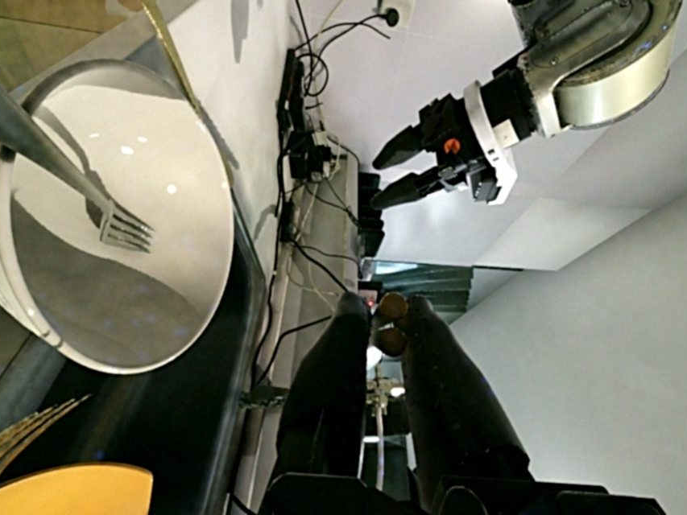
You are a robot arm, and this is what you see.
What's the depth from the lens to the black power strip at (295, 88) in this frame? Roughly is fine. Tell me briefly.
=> It's about 73 cm away.
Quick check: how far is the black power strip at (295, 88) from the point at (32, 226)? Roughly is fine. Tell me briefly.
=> Straight line: 74 cm.
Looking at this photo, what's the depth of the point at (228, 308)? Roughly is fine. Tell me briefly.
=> Maybe 56 cm.
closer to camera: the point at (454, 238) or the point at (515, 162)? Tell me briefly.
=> The point at (515, 162) is nearer the lens.
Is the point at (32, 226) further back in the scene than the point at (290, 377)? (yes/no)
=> No.
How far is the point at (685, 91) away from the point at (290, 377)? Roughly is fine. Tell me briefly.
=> That's roughly 166 cm.
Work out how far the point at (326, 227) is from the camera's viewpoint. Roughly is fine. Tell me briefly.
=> It's 91 cm away.
